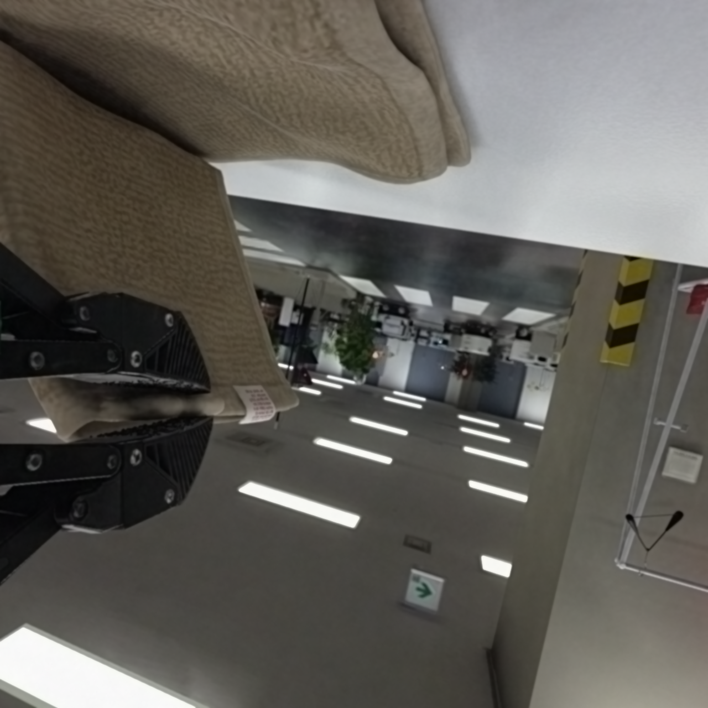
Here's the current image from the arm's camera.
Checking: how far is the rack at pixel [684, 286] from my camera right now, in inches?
Depth: 64.0 inches.
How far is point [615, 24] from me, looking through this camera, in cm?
Roughly 15.0 centimeters.
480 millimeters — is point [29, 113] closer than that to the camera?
Yep
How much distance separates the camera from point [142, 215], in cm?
I'd estimate 24.4 centimeters.
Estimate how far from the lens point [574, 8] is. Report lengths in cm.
Roughly 14.7 centimeters.
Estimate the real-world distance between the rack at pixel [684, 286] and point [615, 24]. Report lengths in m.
Roughly 1.903 meters in a straight line.
